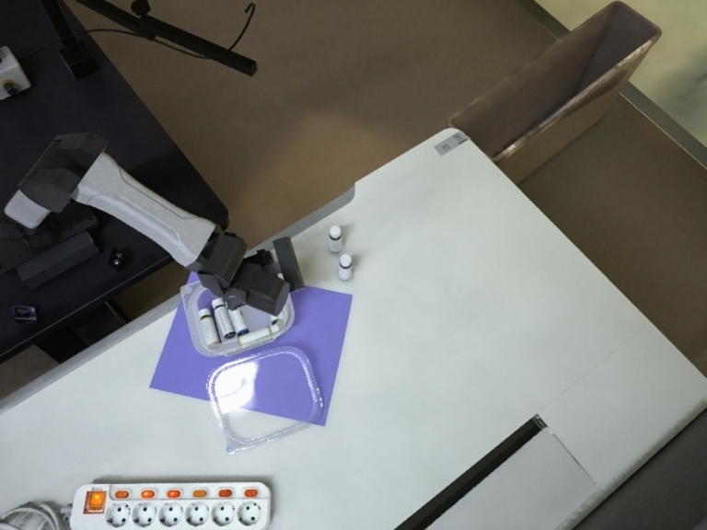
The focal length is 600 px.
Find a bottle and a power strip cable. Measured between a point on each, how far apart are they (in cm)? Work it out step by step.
Bottle: pixel (219, 304), depth ≈ 114.3 cm
Power strip cable: pixel (56, 521), depth ≈ 97.0 cm
Gap in the image plane ≈ 40.8 cm
Depth gap = 114.3 - 97.0 = 17.3 cm
Distance = √(gap in the image plane² + depth gap²) = √(40.8² + 17.3²) = 44.3 cm
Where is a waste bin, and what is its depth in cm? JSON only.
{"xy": [573, 91], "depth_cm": 233.4}
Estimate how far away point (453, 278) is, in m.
1.209
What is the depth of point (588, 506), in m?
1.027
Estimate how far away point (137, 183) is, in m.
0.814
